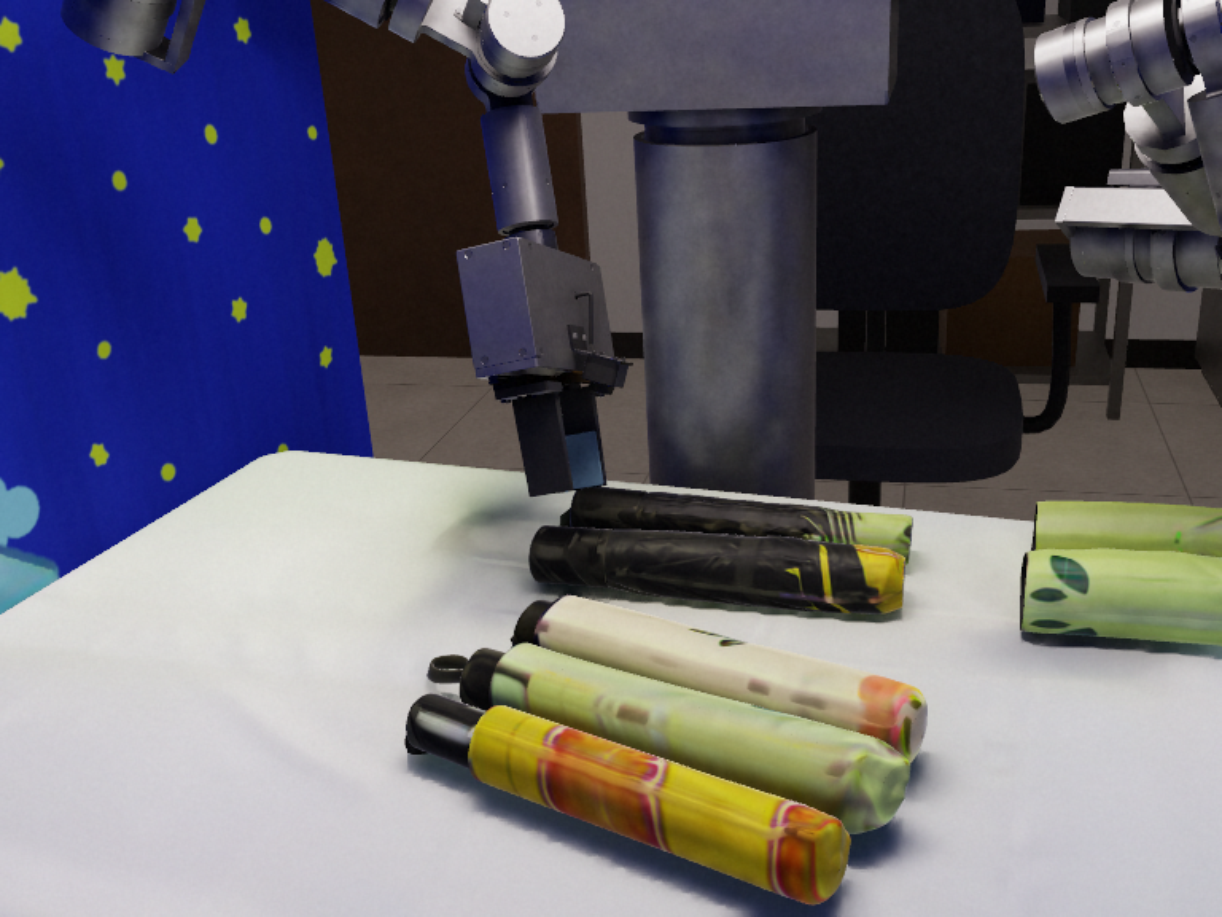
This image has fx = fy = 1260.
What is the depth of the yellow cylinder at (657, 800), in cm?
66.8
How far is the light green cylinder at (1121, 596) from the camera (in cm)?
80.7
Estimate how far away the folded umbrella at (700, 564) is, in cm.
87.8
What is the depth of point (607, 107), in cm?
101.1
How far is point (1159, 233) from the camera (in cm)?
86.5
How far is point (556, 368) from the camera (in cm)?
81.3
